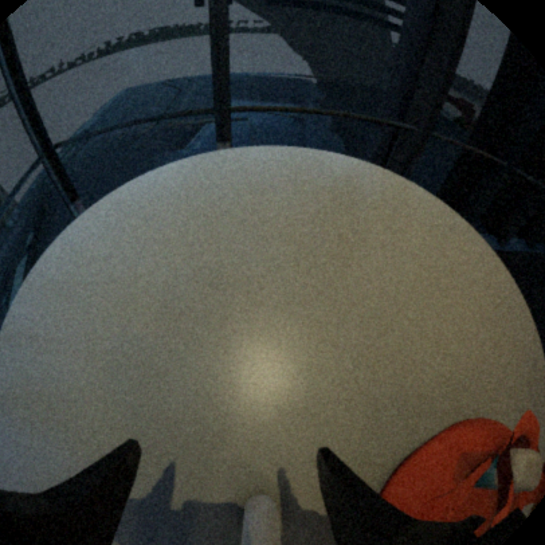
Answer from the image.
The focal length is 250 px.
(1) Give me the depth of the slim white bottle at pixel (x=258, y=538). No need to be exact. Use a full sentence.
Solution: Seen from the camera, the slim white bottle at pixel (x=258, y=538) lies at a depth of 0.09 m.
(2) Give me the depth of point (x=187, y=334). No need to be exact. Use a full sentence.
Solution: Seen from the camera, point (x=187, y=334) lies at a depth of 0.24 m.
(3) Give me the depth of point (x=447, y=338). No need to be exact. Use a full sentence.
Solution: Seen from the camera, point (x=447, y=338) lies at a depth of 0.26 m.
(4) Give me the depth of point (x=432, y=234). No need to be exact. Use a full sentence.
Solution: Seen from the camera, point (x=432, y=234) lies at a depth of 0.36 m.
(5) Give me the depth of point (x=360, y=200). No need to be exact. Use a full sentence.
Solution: Seen from the camera, point (x=360, y=200) lies at a depth of 0.38 m.
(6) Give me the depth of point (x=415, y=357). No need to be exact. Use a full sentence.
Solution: Seen from the camera, point (x=415, y=357) lies at a depth of 0.24 m.
